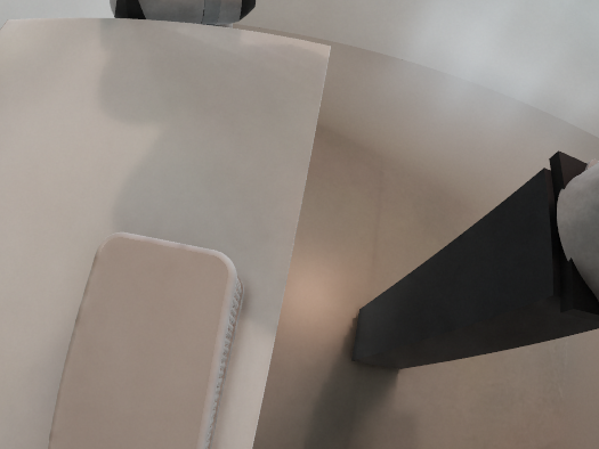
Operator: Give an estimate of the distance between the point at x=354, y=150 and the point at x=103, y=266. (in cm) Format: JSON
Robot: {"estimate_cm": 111.8}
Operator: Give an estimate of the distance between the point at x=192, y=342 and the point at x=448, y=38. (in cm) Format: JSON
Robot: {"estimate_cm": 177.6}
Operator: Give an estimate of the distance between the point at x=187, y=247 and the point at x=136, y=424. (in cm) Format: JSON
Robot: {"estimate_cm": 10.6}
